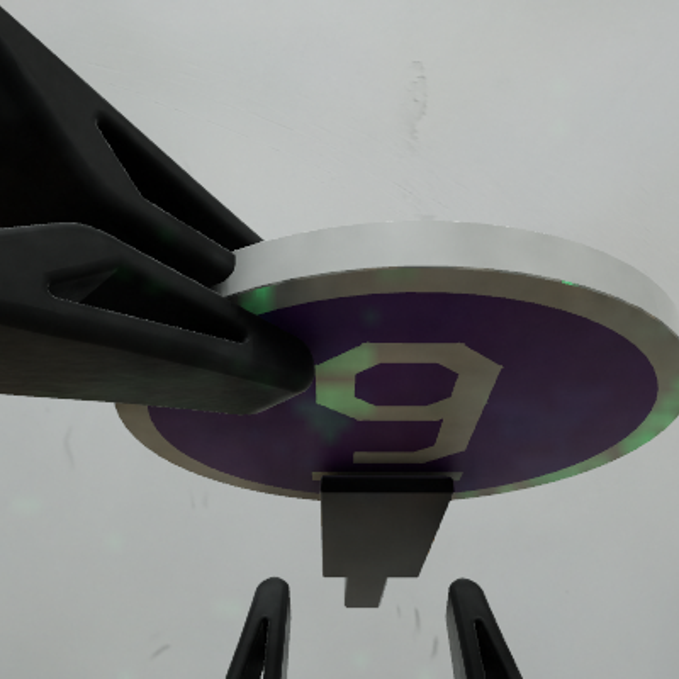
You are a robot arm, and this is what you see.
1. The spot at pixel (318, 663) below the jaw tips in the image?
yes
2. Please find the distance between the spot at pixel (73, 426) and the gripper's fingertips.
roughly 44.5 centimetres
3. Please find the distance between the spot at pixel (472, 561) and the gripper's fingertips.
roughly 43.4 centimetres
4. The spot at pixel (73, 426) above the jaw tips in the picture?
yes
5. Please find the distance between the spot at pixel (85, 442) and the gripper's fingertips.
roughly 44.0 centimetres
